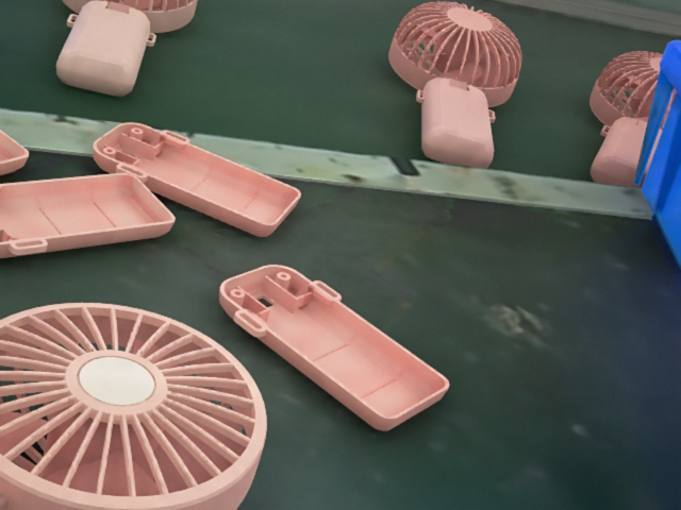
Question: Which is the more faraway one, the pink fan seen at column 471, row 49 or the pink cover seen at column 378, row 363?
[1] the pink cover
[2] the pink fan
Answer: 2

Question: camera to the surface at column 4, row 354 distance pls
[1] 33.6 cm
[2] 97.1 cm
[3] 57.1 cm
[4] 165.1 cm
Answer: 1

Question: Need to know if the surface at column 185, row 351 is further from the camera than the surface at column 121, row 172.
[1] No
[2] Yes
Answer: 1

